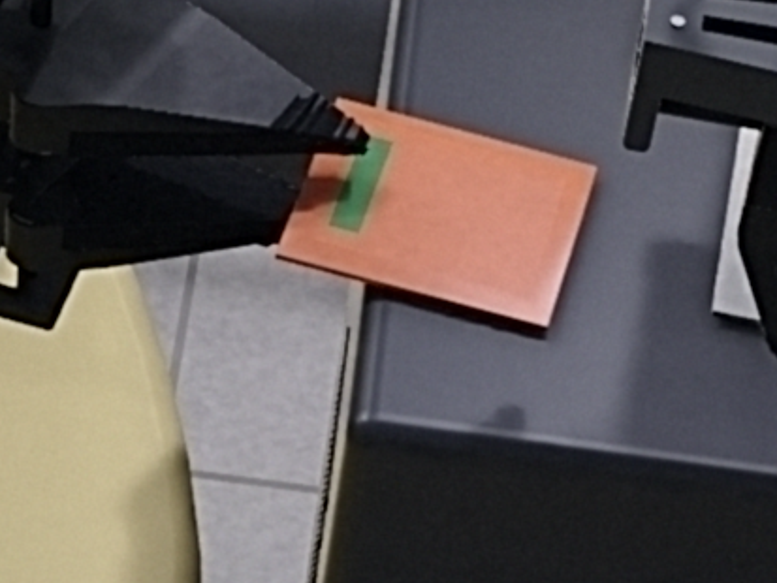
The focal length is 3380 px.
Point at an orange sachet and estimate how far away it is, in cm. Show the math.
Pixel: (392, 230)
Endpoints: (306, 178), (571, 249)
Size in pixels = √((571 − 306)² + (249 − 178)²) = 274 px
True size ≈ 7.4 cm
Distance from the camera = focal length × true size ÷ size in pixels = 3380 × 7.4 ÷ 274 = 91.3 cm
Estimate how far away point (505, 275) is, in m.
0.904
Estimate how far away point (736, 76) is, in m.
0.805
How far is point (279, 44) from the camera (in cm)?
214.7
